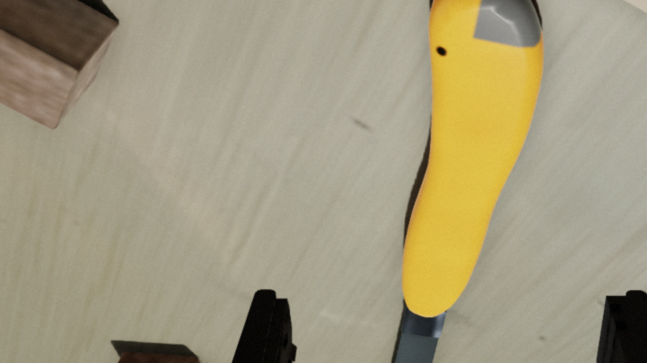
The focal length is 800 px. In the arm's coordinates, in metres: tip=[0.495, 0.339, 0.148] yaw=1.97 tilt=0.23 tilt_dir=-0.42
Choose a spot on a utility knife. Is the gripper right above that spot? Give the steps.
Utility knife: at (503, 53)
Spot straight below the gripper: (496, 24)
Offset right in the picture: about 0.002 m
Offset up in the picture: about -0.010 m
Picture right, in the arm's axes = (cos(yaw), sin(yaw)) = (cos(1.97), sin(1.97)) = (-0.389, 0.921)
Picture up, in the arm's axes = (-sin(yaw), cos(yaw)) = (-0.921, -0.389)
Move = offset right * picture right + offset up * picture up = 0.002 * (-0.389, 0.921) + (-0.010) * (-0.921, -0.389) = (0.008, 0.006) m
Target = tip + move = (0.495, 0.339) + (0.008, 0.006) = (0.503, 0.345) m
Length of the move = sqrt(0.008^2 + 0.006^2) = 0.010 m
Lined up (within 0.02 m)? 0.010 < 0.02, so yes
